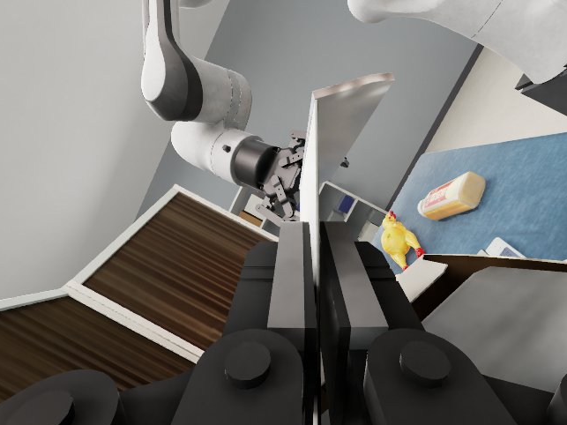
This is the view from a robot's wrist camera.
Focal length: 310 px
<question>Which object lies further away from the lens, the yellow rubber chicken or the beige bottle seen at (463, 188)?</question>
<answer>The yellow rubber chicken</answer>
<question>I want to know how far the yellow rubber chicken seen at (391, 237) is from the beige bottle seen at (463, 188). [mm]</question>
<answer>About 219 mm</answer>
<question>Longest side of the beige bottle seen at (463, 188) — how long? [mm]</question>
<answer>About 133 mm</answer>
